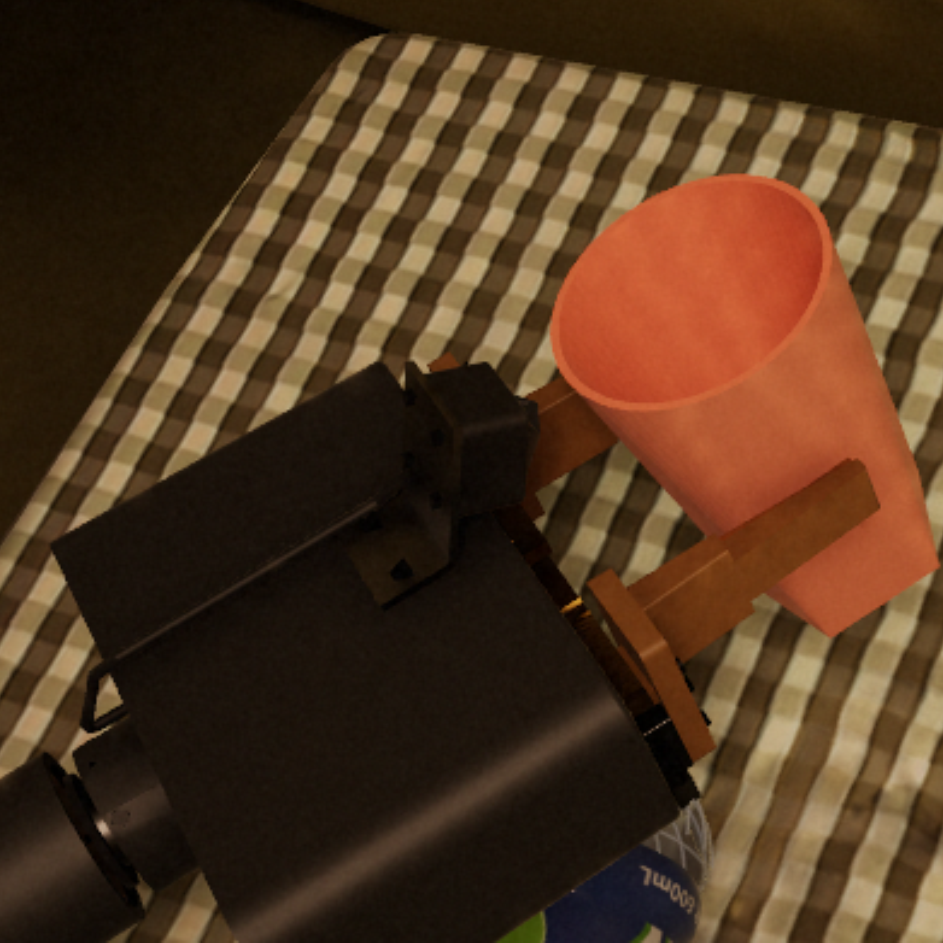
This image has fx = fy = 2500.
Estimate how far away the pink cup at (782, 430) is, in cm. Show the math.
Actual size ≈ 11.1 cm
Opposite edges: (634, 207), (894, 597)
Apparent size = √((894 - 634)² + (597 - 207)²) = 469 px
Distance from the camera = focal length × actual size / apparent size = 2500 × 11.1 / 469 = 59.2 cm
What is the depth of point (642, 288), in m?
0.57
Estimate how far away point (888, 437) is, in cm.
55.6
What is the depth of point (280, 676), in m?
0.52
